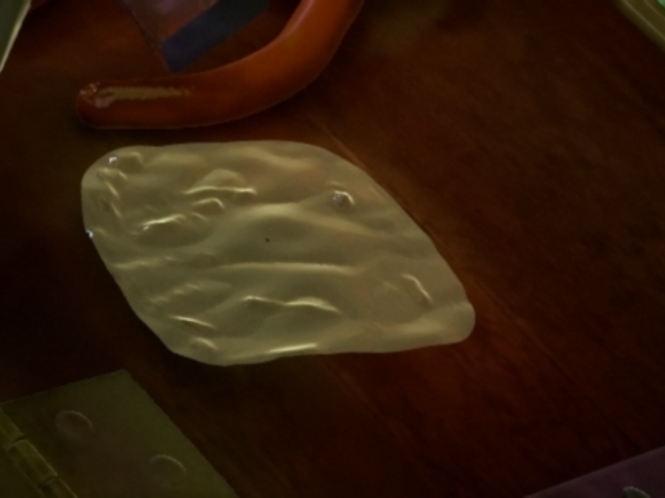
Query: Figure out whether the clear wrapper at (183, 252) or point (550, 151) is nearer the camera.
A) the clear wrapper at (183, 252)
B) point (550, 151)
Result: A
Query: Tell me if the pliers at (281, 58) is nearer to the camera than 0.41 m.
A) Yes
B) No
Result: B
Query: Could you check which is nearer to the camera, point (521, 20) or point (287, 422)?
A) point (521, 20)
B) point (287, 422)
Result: B
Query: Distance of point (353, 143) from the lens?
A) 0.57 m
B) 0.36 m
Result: A
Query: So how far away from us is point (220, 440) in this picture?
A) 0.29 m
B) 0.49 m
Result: B
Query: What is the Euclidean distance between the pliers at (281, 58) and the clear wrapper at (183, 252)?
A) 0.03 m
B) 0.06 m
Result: B
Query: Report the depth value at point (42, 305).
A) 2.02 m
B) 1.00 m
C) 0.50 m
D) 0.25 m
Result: C
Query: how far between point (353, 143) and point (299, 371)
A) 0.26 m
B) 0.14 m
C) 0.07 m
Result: C
